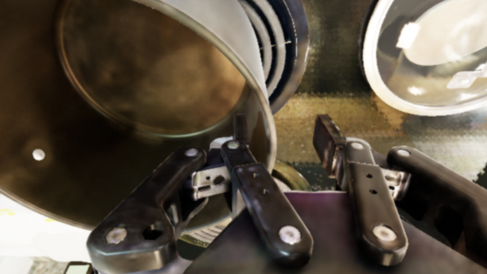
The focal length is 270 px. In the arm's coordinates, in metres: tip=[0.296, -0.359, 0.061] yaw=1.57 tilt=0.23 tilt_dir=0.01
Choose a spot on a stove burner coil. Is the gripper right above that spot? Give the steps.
Stove burner coil: at (266, 61)
Where the gripper would land: (267, 65)
Offset right in the picture: about -0.001 m
Offset up in the picture: about 0.004 m
Picture right, in the arm's axes = (cos(yaw), sin(yaw)) = (cos(1.57), sin(1.57)) = (0.001, 1.000)
Picture up, in the arm's axes = (-sin(yaw), cos(yaw)) = (-1.000, 0.001)
Move = offset right * picture right + offset up * picture up = -0.001 * (0.001, 1.000) + 0.004 * (-1.000, 0.001) = (-0.004, -0.001) m
Target = tip + move = (0.296, -0.359) + (-0.004, -0.001) = (0.292, -0.360) m
Length of the move = sqrt((-0.004)^2 + (-0.001)^2) = 0.004 m
Lined up (within 0.02 m)? 0.004 < 0.02, so yes
